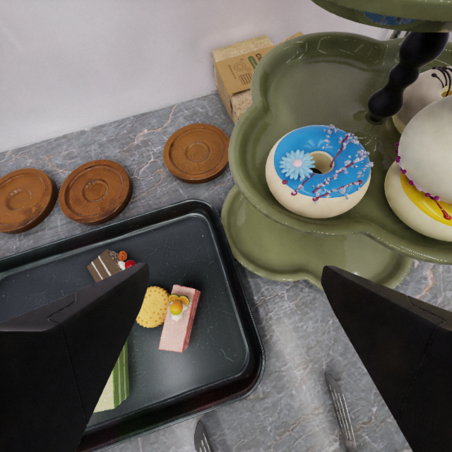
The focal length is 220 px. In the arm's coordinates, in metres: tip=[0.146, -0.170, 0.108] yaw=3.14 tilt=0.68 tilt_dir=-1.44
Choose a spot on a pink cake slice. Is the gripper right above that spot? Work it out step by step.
Pink cake slice: pixel (185, 306)
Spot straight below the gripper: (239, 291)
Gap right in the picture: about -0.059 m
Gap up in the picture: about -0.017 m
Picture right, in the arm's axes = (cos(yaw), sin(yaw)) = (cos(3.14), sin(3.14)) = (-1.000, 0.002)
Picture up, in the arm's axes = (-sin(yaw), cos(yaw)) = (-0.002, -1.000)
Move = gap right * picture right + gap up * picture up = -0.059 * (-1.000, 0.002) + (-0.017) * (-0.002, -1.000) = (0.059, 0.017) m
New position = tip + move = (0.146, -0.170) + (0.059, 0.017) = (0.205, -0.153) m
Distance to move = sqrt(0.059^2 + 0.017^2) = 0.061 m
Lined up (within 0.02 m)? 0.061 >= 0.02, so no
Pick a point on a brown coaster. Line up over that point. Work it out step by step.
Brown coaster: pixel (39, 198)
Spot straight below the gripper: (239, 291)
Gap right in the picture: about -0.305 m
Gap up in the picture: about 0.138 m
Picture right, in the arm's axes = (cos(yaw), sin(yaw)) = (cos(3.14), sin(3.14)) = (-1.000, 0.002)
Picture up, in the arm's axes = (-sin(yaw), cos(yaw)) = (-0.002, -1.000)
Move = gap right * picture right + gap up * picture up = -0.305 * (-1.000, 0.002) + 0.138 * (-0.002, -1.000) = (0.305, -0.139) m
New position = tip + move = (0.146, -0.170) + (0.305, -0.139) = (0.451, -0.309) m
Distance to move = sqrt(0.305^2 + (-0.139)^2) = 0.335 m
Lined up already (within 0.02 m)? 0.335 >= 0.02, so no
